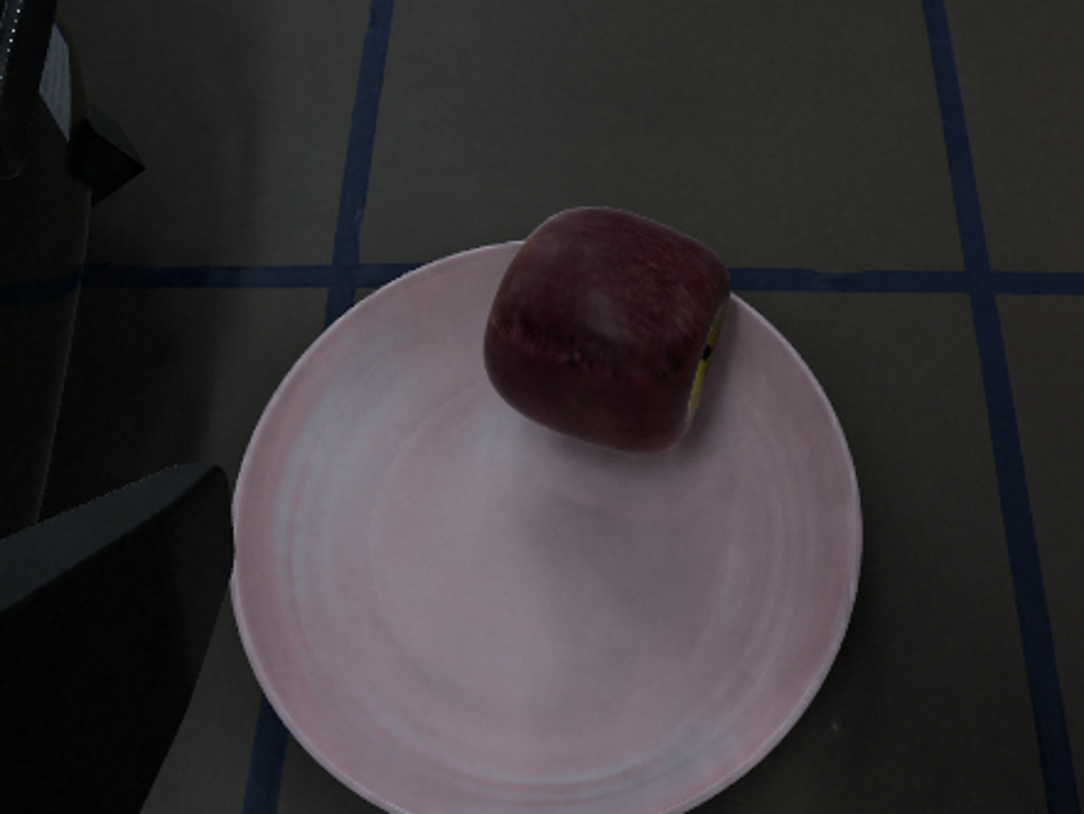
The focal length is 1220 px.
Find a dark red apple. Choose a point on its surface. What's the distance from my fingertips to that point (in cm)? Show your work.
Where the fingertips would meet: at (705, 526), depth ≈ 11.2 cm
Dark red apple: at (635, 370), depth ≈ 36.0 cm
Ahead = object depth - fingertip depth = 36.0 - 11.2 = 24.8 cm
Right of the fingertips ≈ -0.6 cm
Down from the fingertips ≈ 0.7 cm
Straight-line distance = sqrt(ahead^2 + right^2 + down^2) = sqrt(24.8^2 + (-0.6)^2 + 0.7^2) = 24.8 cm
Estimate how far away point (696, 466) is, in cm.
41.8
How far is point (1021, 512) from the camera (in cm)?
41.8
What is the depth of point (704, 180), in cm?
48.8
